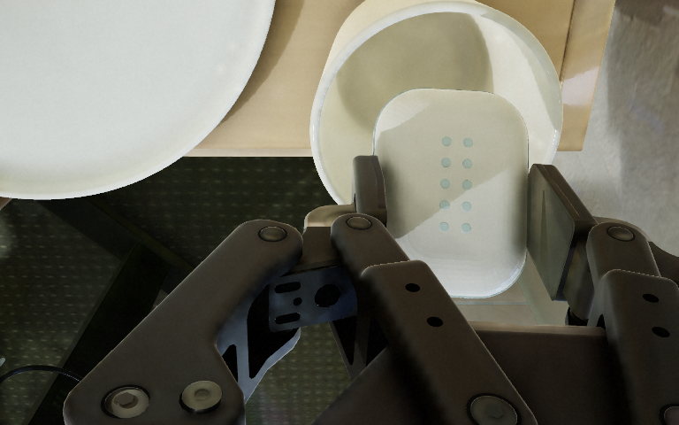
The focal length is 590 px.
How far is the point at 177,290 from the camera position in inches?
3.96

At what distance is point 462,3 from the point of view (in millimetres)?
191

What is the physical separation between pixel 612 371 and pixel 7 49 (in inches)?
11.93

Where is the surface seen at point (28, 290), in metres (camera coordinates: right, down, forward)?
(-0.675, 0.170, 1.274)

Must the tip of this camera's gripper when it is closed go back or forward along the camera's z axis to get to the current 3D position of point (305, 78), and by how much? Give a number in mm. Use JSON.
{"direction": "forward", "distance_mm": 132}

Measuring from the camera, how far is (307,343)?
4.381ft

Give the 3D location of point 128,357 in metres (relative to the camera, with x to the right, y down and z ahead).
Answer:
(-0.031, 0.021, 0.086)

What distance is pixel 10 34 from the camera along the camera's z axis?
0.284m

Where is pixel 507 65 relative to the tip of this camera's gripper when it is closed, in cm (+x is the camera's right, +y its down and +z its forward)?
(4.0, -5.5, 7.9)

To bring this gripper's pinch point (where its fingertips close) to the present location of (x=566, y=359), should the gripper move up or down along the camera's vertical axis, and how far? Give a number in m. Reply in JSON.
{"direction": "down", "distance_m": 0.031}

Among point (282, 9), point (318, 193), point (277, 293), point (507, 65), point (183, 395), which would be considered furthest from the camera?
point (318, 193)

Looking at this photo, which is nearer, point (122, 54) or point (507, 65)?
point (507, 65)

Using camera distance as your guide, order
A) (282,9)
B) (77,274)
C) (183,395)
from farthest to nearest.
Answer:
(77,274), (282,9), (183,395)

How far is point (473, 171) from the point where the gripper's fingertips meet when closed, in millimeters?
12

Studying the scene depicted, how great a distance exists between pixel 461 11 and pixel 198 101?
0.514ft

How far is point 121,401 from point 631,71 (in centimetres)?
48.6

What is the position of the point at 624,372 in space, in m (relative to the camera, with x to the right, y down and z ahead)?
(0.041, 0.023, 0.085)

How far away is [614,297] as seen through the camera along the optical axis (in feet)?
0.324

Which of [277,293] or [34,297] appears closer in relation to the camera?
[277,293]

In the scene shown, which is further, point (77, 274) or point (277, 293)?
point (77, 274)

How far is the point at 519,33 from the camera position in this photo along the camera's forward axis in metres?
0.195

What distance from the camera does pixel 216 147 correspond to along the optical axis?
32.2 centimetres

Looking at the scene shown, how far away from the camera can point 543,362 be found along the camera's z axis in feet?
0.303

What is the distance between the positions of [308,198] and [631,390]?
3.554ft

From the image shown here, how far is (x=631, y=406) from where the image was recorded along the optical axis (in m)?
0.079

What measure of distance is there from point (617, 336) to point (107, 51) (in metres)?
0.271

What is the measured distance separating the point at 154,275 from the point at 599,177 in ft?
2.696
